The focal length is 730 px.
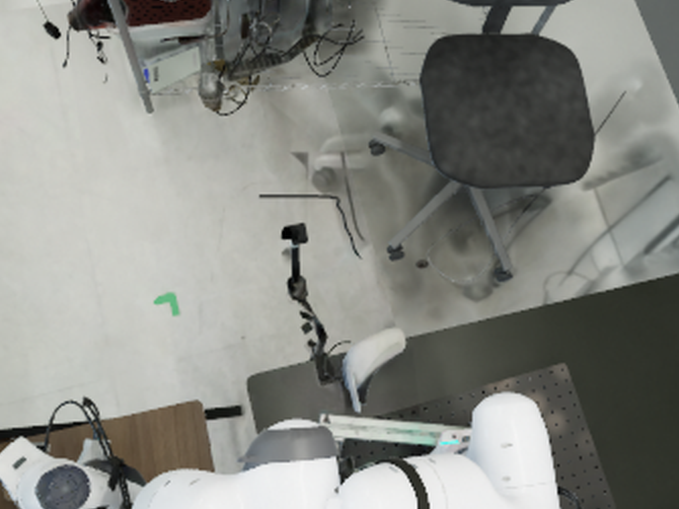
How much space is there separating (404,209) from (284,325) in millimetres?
544

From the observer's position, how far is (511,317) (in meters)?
1.506

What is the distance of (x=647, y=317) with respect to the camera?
153.5cm

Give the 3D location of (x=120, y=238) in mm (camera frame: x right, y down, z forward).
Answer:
(-665, -50, 2270)

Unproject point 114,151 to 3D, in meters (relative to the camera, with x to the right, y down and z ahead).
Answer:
(-0.708, -0.327, 2.348)

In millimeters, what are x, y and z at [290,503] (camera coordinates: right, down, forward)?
(-55, 289, 851)

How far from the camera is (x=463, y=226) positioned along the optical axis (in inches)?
93.83

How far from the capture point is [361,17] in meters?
2.574

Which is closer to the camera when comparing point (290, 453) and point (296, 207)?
point (290, 453)

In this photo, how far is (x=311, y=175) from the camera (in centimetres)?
238.5

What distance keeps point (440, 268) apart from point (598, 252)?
55.2 cm

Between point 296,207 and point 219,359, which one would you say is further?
point 296,207

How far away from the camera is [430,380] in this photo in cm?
145.3

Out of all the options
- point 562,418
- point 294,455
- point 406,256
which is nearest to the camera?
point 294,455

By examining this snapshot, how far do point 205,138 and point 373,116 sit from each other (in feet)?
1.848

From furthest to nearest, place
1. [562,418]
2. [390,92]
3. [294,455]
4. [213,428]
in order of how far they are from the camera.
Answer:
[390,92] → [213,428] → [562,418] → [294,455]

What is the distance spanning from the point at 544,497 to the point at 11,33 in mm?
2241

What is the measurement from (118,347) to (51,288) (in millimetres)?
268

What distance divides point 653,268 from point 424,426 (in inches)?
54.90

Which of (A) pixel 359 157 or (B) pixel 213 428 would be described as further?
(A) pixel 359 157

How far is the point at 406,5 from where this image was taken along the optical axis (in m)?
2.606

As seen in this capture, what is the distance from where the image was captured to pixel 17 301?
2190mm

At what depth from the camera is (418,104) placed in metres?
2.496
